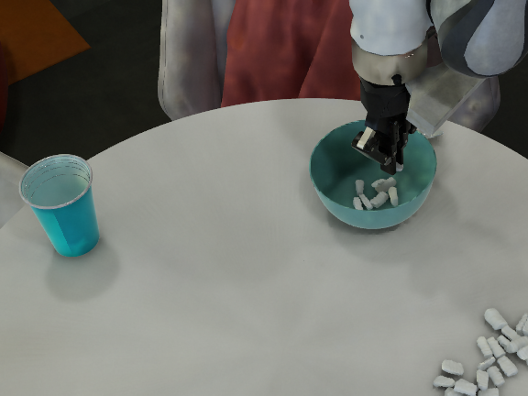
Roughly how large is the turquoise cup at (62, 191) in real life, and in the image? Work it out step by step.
Real size: about 13.7 cm
Edge pixels: (41, 159), (97, 244)
Size in pixels = sqrt((97 - 41)^2 + (244 - 159)^2) = 102 px
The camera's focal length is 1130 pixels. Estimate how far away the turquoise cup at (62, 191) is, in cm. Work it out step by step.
Distance from the camera = focal length * real size / size in pixels = 1130 * 13.7 / 102 = 151.8 cm
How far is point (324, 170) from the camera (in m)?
1.548
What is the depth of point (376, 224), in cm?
146.9
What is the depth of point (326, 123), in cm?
165.5
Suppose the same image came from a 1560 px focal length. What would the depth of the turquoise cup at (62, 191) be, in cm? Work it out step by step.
Distance from the camera = focal length * real size / size in pixels = 1560 * 13.7 / 102 = 209.5 cm
